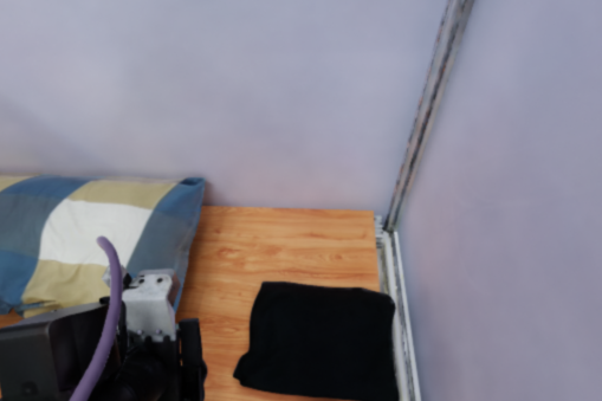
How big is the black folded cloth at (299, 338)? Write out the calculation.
Real size ≈ 27.7 cm
Endpoints: (249, 333), (392, 348)
Size in pixels = √((392 - 249)² + (348 - 333)²) = 144 px
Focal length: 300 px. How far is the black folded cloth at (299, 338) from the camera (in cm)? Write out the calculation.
Depth = focal length × real size / size in pixels = 300 × 27.7 / 144 = 57.7 cm
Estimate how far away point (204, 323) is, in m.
0.615
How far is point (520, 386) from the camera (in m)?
0.280
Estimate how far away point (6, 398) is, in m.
0.192
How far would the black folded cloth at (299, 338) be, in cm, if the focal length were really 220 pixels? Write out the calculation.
Depth = focal length × real size / size in pixels = 220 × 27.7 / 144 = 42.3 cm
